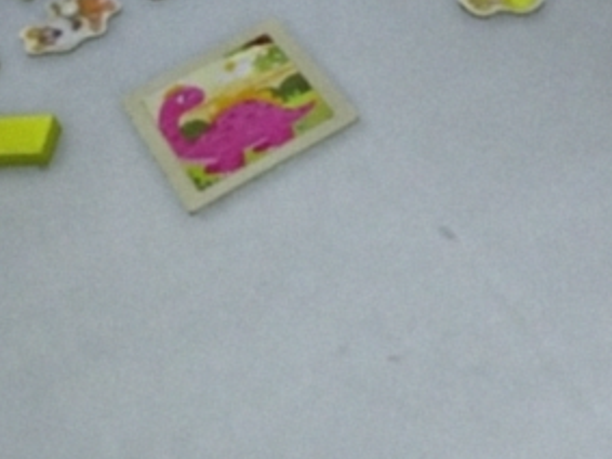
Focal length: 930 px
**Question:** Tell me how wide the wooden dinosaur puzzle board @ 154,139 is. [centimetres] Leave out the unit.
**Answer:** 11.1

